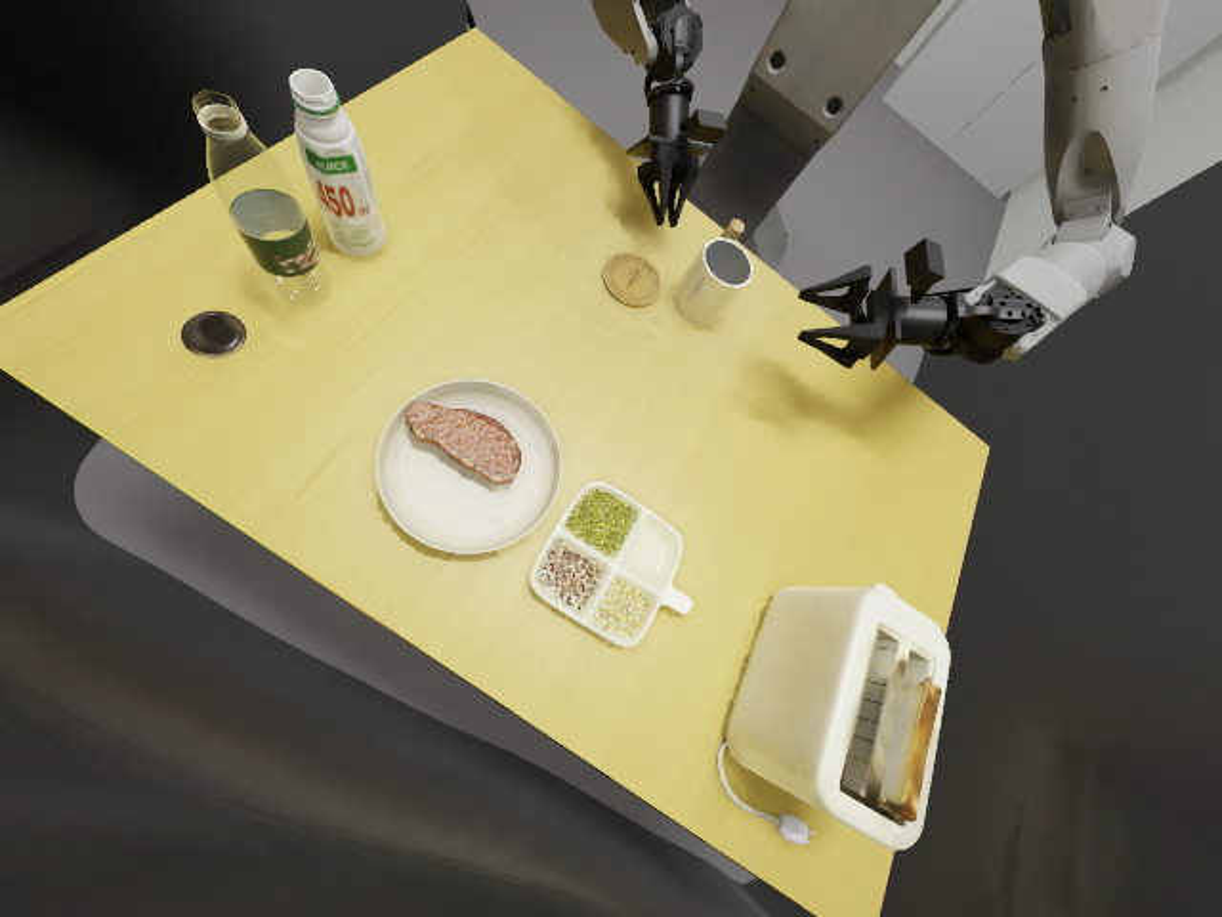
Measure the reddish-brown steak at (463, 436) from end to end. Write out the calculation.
Real size ≈ 14.0 cm
Endpoints: (410, 406), (517, 468)
Size in the image = √((517 - 410)² + (468 - 406)²) = 124 px
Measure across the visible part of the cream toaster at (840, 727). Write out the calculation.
Real size ≈ 22.3 cm
Endpoints: (815, 805), (887, 588)
Size in the image = √((887 - 815)² + (805 - 588)²) = 229 px
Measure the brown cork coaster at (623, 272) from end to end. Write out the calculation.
Real size ≈ 9.7 cm
Endpoints: (610, 258), (653, 301)
Size in the image = √((653 - 610)² + (301 - 258)²) = 61 px
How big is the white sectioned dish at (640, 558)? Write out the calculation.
Real size ≈ 19.7 cm
Endpoints: (555, 529), (689, 612)
Size in the image = √((689 - 555)² + (612 - 529)²) = 158 px
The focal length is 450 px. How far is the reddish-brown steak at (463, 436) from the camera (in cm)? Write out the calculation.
Distance from the camera = focal length × real size / size in the image = 450 × 14.0 / 124 = 50.8 cm
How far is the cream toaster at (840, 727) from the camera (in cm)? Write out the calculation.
Distance from the camera = focal length × real size / size in the image = 450 × 22.3 / 229 = 43.8 cm
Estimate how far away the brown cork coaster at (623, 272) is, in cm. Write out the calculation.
Distance from the camera = focal length × real size / size in the image = 450 × 9.7 / 61 = 71.6 cm
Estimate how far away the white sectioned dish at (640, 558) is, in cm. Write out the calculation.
Distance from the camera = focal length × real size / size in the image = 450 × 19.7 / 158 = 56.1 cm
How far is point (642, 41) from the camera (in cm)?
59.2
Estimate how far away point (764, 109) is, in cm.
84.0
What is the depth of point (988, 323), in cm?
50.8
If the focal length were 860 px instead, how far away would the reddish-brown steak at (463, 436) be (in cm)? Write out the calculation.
Distance from the camera = focal length × real size / size in the image = 860 × 14.0 / 124 = 97.1 cm
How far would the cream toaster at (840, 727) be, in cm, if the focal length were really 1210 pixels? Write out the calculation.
Distance from the camera = focal length × real size / size in the image = 1210 × 22.3 / 229 = 117.8 cm
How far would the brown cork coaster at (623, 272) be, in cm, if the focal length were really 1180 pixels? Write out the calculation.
Distance from the camera = focal length × real size / size in the image = 1180 × 9.7 / 61 = 187.6 cm
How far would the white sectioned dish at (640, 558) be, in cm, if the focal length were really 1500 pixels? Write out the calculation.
Distance from the camera = focal length × real size / size in the image = 1500 × 19.7 / 158 = 187.0 cm
